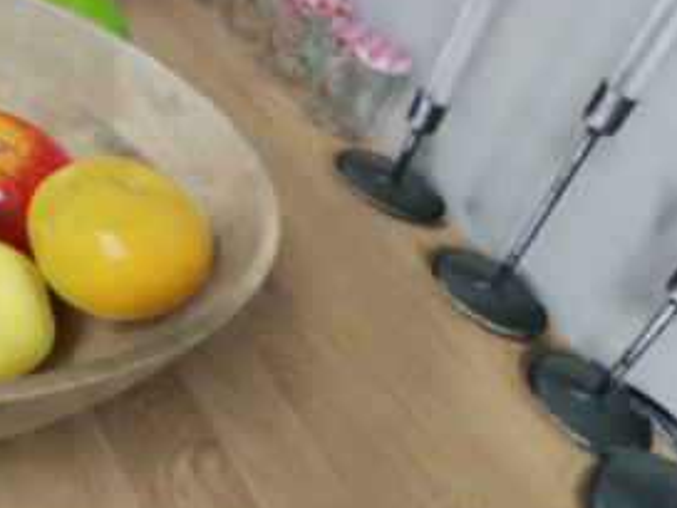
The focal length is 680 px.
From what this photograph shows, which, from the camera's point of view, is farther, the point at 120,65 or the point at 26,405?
the point at 120,65

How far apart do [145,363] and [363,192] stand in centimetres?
44.2

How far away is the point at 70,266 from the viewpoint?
0.289m

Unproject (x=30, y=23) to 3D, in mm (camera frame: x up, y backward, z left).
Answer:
(117, -427, 158)

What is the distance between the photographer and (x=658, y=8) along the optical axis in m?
0.471

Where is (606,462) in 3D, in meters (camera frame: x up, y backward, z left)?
(-0.143, -0.437, -0.186)

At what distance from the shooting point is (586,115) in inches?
20.05

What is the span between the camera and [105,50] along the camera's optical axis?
42.5 cm

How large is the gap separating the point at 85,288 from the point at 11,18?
20.4cm

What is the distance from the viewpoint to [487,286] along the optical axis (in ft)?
1.947

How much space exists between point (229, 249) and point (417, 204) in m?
0.366

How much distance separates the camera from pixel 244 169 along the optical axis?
0.372m

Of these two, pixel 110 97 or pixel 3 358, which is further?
pixel 110 97

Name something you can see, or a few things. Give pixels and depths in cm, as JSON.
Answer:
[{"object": "golden-yellow fruit", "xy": [95, 224], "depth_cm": 28.8}]

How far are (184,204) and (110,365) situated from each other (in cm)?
10.8

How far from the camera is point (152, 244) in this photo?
0.293 metres

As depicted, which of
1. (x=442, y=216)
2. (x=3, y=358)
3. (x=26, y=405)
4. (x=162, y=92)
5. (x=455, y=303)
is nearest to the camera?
(x=26, y=405)

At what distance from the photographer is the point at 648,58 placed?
0.478m
